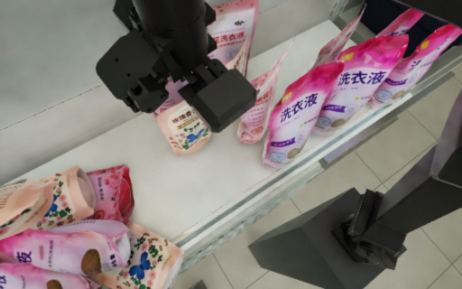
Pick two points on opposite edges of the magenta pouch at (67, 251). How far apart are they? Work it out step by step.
Actual span ~ 7.2 cm
Endpoints: (67, 223), (67, 273)
Span in pixels = 273 - 223 = 50 px
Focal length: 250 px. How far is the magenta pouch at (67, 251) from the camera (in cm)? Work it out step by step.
Distance = focal length * actual span / span in pixels = 250 * 7.2 / 50 = 36.0 cm
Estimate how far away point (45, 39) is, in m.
0.321
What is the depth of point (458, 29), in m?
0.425
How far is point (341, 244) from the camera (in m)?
0.464
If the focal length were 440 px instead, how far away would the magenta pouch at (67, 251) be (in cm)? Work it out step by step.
Distance = focal length * actual span / span in pixels = 440 * 7.2 / 50 = 63.4 cm
